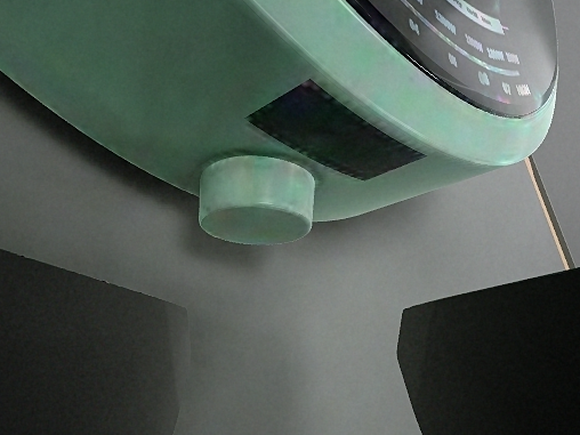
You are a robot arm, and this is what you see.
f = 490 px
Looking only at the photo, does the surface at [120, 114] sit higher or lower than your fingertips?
In the photo, the surface at [120, 114] appears higher than the fingertips.
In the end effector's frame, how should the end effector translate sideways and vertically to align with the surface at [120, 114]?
Move 1.3 inches to the left and 1.4 inches up.
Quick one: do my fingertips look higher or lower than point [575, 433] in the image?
The fingertips are higher in the image.
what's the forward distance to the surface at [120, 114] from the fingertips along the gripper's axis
Around 0.8 inches forward.
